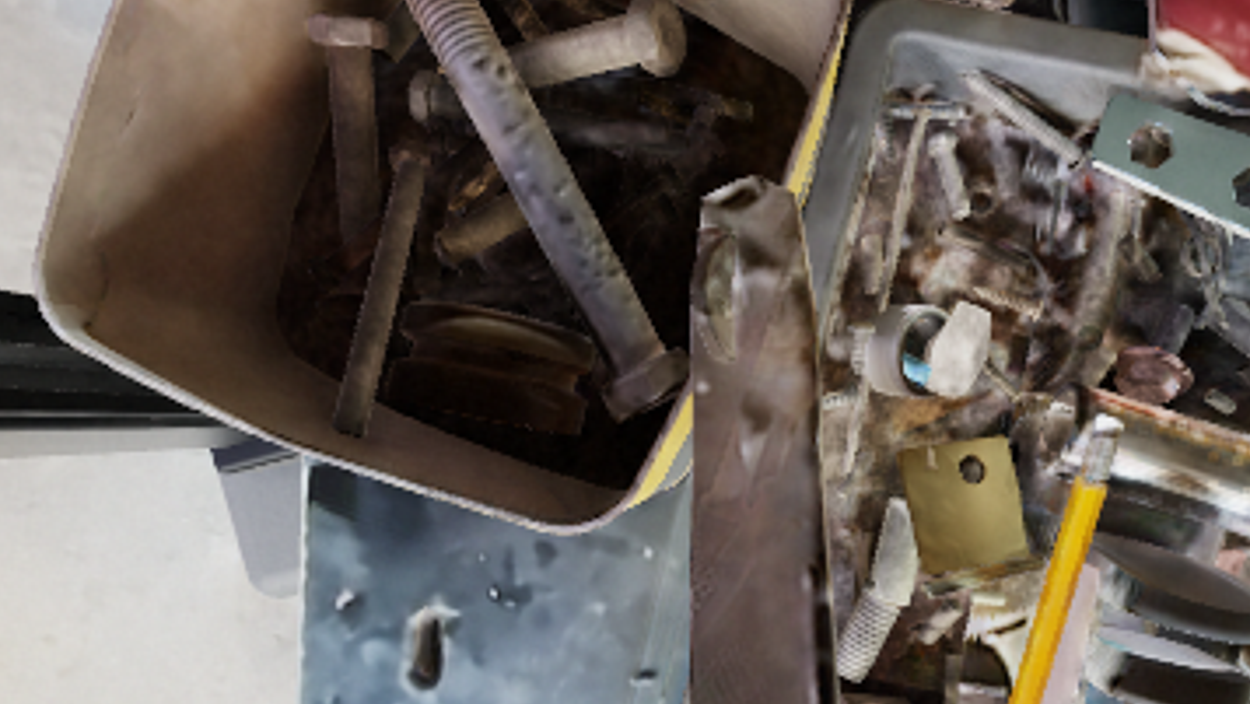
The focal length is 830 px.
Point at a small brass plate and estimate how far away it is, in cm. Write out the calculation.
Position in the image: (940, 495)
Opposite edges: (957, 441), (985, 584)
Apparent size = sqrt((985 - 957)^2 + (584 - 441)^2) = 146 px
Real size ≈ 4.2 cm
Depth = focal length * real size / apparent size = 830 * 4.2 / 146 = 23.9 cm
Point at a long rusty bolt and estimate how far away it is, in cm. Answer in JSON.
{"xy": [565, 246], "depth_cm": 20.7}
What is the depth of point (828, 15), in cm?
17.9
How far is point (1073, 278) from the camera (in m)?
0.245
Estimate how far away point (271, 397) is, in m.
0.192
